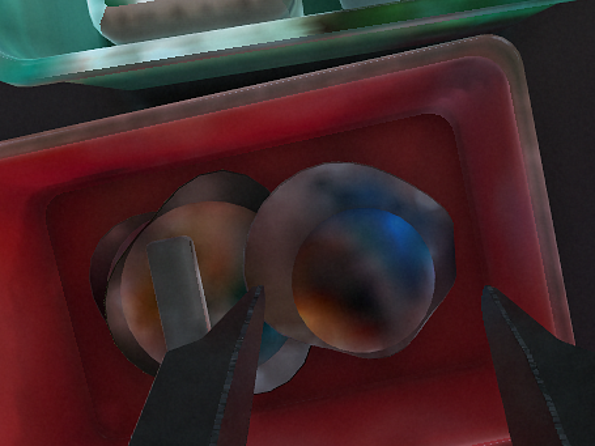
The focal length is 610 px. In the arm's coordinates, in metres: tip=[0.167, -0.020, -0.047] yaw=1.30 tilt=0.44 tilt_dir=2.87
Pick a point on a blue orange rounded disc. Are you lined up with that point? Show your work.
Blue orange rounded disc: at (373, 240)
Where the gripper would land: (367, 273)
Offset right in the image ≈ 0.001 m
Offset up in the image ≈ 0.010 m
Image right, in the arm's axes = (cos(yaw), sin(yaw)) = (cos(1.30), sin(1.30)) = (0.267, 0.964)
Image up, in the arm's axes = (-sin(yaw), cos(yaw)) = (-0.964, 0.267)
Move = offset right × image right + offset up × image up = 0.001 × (0.267, 0.964) + 0.010 × (-0.964, 0.267) = (-0.009, 0.004) m
Target = tip + move = (0.167, -0.020) + (-0.009, 0.004) = (0.158, -0.016) m
Length of the move = √((-0.009)² + 0.004²) = 0.010 m
Lined up (within 0.02 m)? 0.010 < 0.02, so yes
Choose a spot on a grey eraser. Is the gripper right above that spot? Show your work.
Grey eraser: at (173, 298)
Where the gripper would land: (367, 273)
Offset right in the image ≈ -0.056 m
Offset up in the image ≈ -0.006 m
Image right, in the arm's axes = (cos(yaw), sin(yaw)) = (cos(1.30), sin(1.30)) = (0.267, 0.964)
Image up, in the arm's axes = (-sin(yaw), cos(yaw)) = (-0.964, 0.267)
Move = offset right × image right + offset up × image up = -0.056 × (0.267, 0.964) + (-0.006) × (-0.964, 0.267) = (-0.009, -0.056) m
Target = tip + move = (0.167, -0.020) + (-0.009, -0.056) = (0.158, -0.076) m
Length of the move = √((-0.009)² + (-0.056)²) = 0.057 m
Lined up (within 0.02 m)? 0.057 ≥ 0.02, so no
